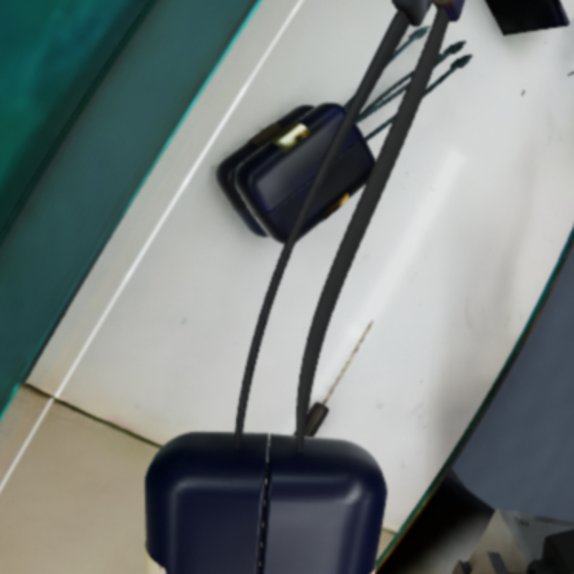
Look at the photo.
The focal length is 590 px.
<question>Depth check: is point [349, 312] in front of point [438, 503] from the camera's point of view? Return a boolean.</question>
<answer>True</answer>
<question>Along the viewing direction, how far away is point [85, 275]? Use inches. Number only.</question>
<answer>15</answer>
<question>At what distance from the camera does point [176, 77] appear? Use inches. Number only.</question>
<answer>14</answer>
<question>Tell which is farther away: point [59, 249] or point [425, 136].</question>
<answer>point [425, 136]</answer>
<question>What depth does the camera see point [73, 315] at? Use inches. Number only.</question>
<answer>15</answer>
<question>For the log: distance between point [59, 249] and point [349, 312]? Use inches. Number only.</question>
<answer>9</answer>
